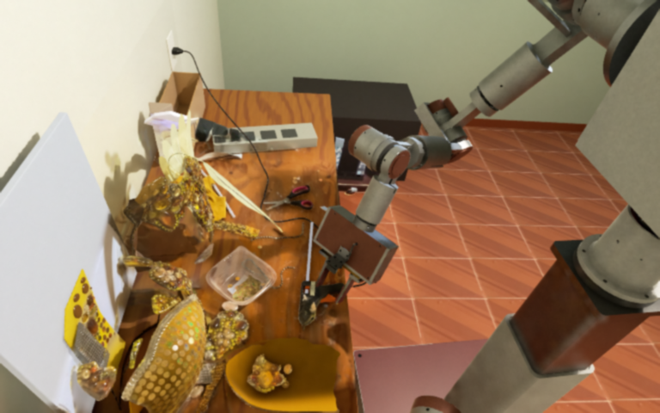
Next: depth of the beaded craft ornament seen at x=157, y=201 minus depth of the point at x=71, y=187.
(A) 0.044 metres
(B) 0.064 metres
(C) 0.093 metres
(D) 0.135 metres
D
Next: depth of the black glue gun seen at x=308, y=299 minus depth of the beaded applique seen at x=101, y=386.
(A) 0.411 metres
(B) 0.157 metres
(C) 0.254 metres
C
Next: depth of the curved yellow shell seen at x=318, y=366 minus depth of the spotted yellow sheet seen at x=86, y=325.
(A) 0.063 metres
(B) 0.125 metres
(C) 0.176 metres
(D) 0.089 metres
B
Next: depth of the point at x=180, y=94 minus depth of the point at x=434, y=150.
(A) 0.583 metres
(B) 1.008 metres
A
